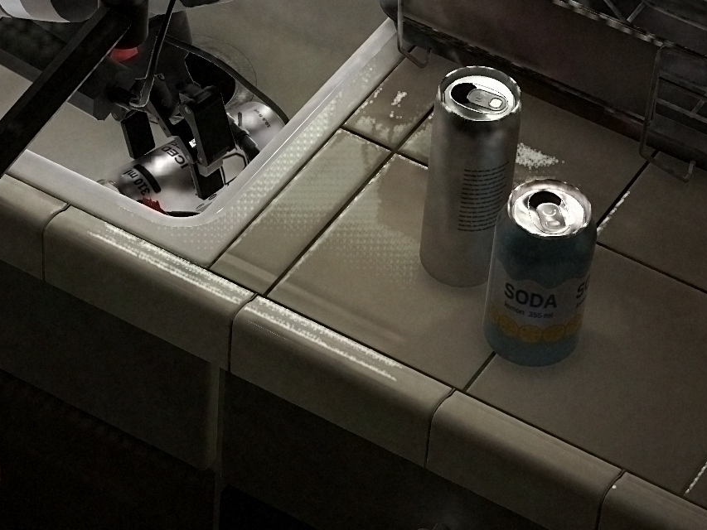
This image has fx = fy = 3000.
Question: How far does the camera sit from the blue drink can at (530,296)?
Answer: 1.93 m

Question: Is the spot at (443,112) at less than 1 m from the camera? Reply YES or NO.
Answer: NO

Question: What is the depth value of the silver can at (462,251)?
Answer: 2.00 m

Question: What's the distance to the spot at (270,444) from the camera position?
Answer: 2.10 m

Question: I need to know if the spot at (26,469) is closer than 6 m to the camera. Reply YES or NO.
Answer: YES

